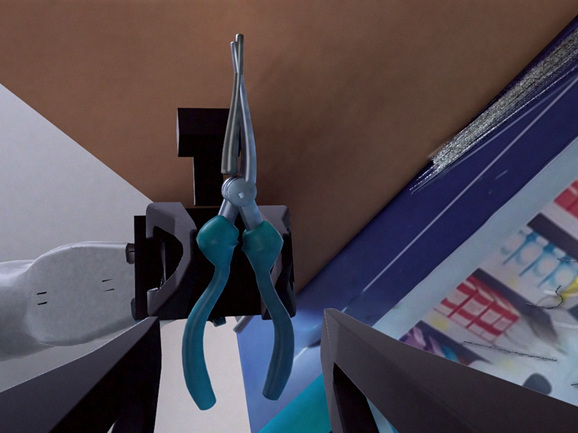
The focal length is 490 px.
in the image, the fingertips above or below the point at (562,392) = above
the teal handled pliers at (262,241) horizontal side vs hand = right
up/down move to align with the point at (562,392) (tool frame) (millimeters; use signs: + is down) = +136
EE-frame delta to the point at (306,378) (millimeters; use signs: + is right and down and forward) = (+75, +266, +305)
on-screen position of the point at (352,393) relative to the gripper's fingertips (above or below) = below
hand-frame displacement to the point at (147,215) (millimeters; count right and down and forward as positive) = (-50, +29, +159)
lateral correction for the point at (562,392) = right
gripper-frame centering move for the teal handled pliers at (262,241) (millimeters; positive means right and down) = (+11, +15)
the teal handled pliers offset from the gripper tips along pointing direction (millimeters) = 92
